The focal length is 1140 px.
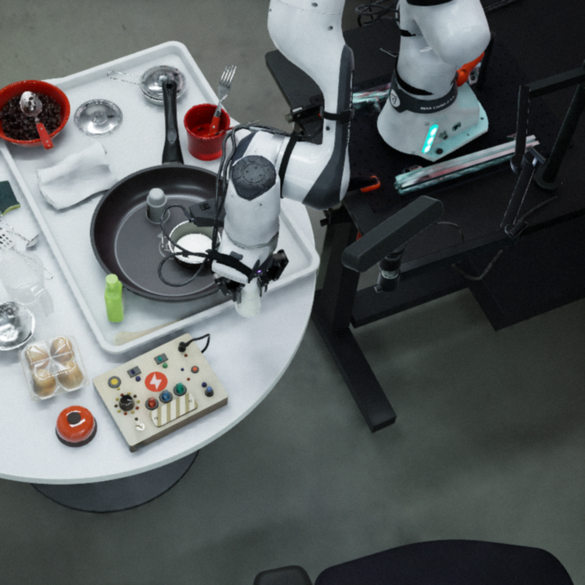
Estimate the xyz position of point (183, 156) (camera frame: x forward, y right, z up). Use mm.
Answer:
(2297, -220, 275)

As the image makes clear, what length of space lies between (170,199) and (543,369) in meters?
1.194

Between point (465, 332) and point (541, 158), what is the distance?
1.226m

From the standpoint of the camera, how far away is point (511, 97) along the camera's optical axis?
2.364 meters

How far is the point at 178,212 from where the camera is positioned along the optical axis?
7.277ft

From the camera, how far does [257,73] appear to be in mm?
3410

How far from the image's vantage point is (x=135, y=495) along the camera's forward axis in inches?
105.15

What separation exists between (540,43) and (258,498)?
1.226 metres

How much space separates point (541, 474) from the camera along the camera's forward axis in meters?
2.777

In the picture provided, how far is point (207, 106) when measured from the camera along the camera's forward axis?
2.272 m

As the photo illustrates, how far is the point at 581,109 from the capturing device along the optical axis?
81.04 inches

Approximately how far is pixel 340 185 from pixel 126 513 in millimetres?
1218

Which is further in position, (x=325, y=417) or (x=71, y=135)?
(x=325, y=417)

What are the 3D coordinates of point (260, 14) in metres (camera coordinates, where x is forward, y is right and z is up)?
(3.540, -0.099, 0.866)

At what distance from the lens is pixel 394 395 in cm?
286.7

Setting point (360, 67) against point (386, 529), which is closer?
point (360, 67)

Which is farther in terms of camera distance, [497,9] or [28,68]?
[28,68]
